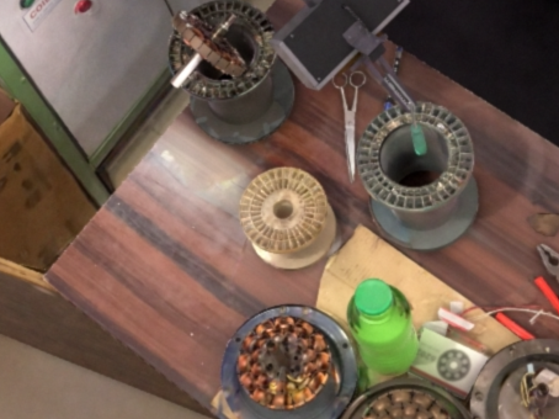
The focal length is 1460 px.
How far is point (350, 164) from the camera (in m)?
2.146
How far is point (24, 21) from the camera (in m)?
2.413
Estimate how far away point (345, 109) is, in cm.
218.2
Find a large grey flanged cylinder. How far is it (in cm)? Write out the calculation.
Position in the image: (400, 217)
Edge pixels: (364, 186), (472, 168)
Span in the image = √((472 − 364)² + (186 − 168)²) = 109 px
Actual span ≈ 14.6 cm
Depth = focal length × actual span / span in the image = 1460 × 14.6 / 109 = 195.6 cm
